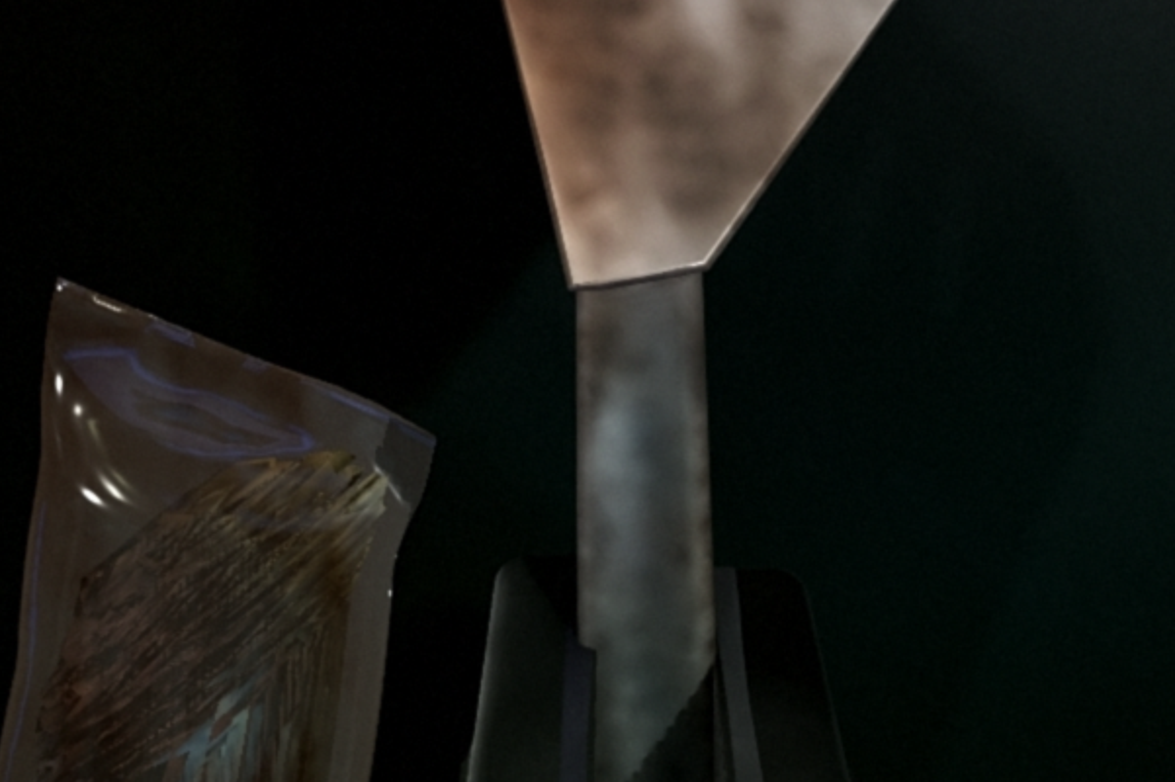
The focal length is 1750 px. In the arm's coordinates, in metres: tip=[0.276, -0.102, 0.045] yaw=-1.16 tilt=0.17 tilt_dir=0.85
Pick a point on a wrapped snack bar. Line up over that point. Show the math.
Wrapped snack bar: at (169, 673)
Where the gripper would land: (687, 448)
Offset right in the image ≈ -0.051 m
Offset up in the image ≈ -0.019 m
Image right, in the arm's axes = (cos(yaw), sin(yaw)) = (cos(-1.16), sin(-1.16)) = (0.399, -0.917)
Image up, in the arm's axes = (-sin(yaw), cos(yaw)) = (0.917, 0.399)
Move = offset right × image right + offset up × image up = -0.051 × (0.399, -0.917) + (-0.019) × (0.917, 0.399) = (-0.038, 0.039) m
New position = tip + move = (0.276, -0.102) + (-0.038, 0.039) = (0.238, -0.063) m
Length of the move = √((-0.038)² + 0.039²) = 0.054 m
Already lined up (within 0.02 m)? 0.054 ≥ 0.02, so no
